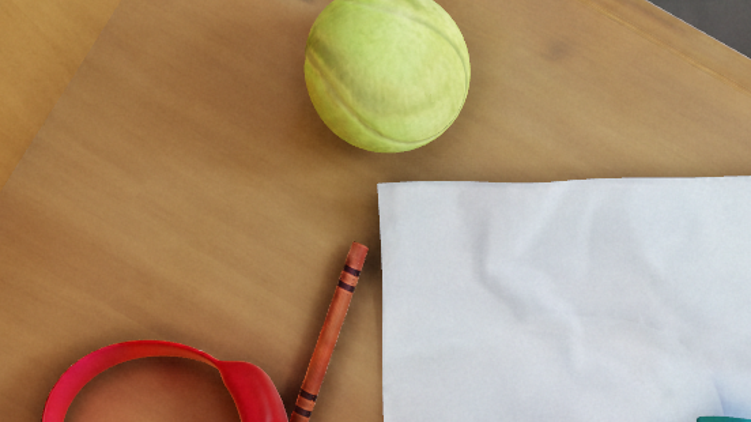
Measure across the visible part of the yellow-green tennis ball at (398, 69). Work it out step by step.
True span ≈ 6.2 cm
Edges: (304, 69), (470, 69)
Span in the image = 470 - 304 = 166 px
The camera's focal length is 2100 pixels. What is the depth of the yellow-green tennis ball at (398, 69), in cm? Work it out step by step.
Depth = focal length · true span / span in the image = 2100 · 6.2 / 166 = 78.4 cm
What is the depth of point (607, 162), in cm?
82.3
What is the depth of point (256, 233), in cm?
82.2
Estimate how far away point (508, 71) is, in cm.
82.9
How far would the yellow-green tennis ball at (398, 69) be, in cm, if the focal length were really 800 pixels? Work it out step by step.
Depth = focal length · true span / span in the image = 800 · 6.2 / 166 = 29.9 cm
